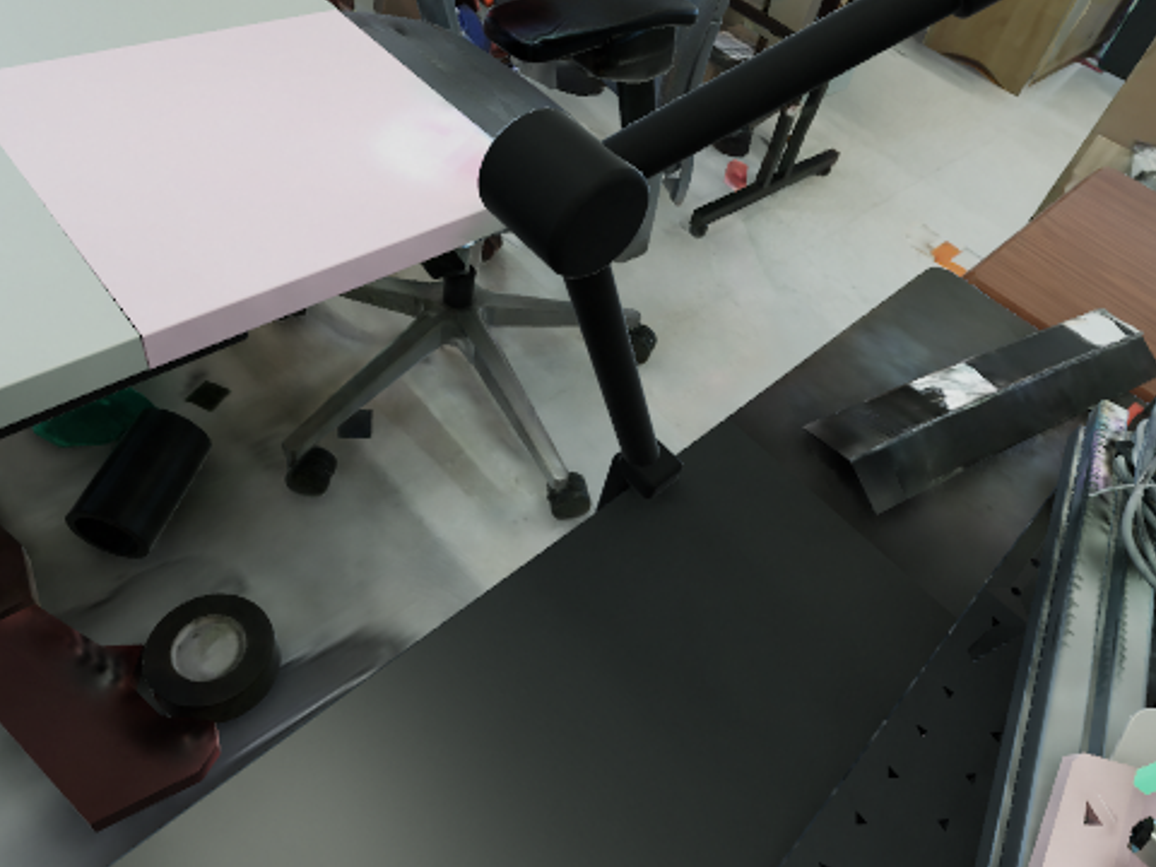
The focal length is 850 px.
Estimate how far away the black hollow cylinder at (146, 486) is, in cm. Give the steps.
True size ≈ 11.2 cm
Edge pixels: (106, 460), (177, 507)
Apparent size = √((177 - 106)² + (507 - 460)²) = 85 px
Depth = focal length · true size / apparent size = 850 · 11.2 / 85 = 112.0 cm
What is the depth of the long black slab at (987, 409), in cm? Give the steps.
True size ≈ 6.3 cm
Edge pixels: (963, 360), (1006, 448)
Apparent size = √((1006 - 963)² + (448 - 360)²) = 98 px
Depth = focal length · true size / apparent size = 850 · 6.3 / 98 = 54.6 cm
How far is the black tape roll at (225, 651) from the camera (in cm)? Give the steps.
True size ≈ 15.9 cm
Edge pixels: (183, 602), (239, 714)
Apparent size = √((239 - 183)² + (714 - 602)²) = 125 px
Depth = focal length · true size / apparent size = 850 · 15.9 / 125 = 108.1 cm
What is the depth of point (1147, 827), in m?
0.27
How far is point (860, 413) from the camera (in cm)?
50.2
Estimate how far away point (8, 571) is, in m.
1.08
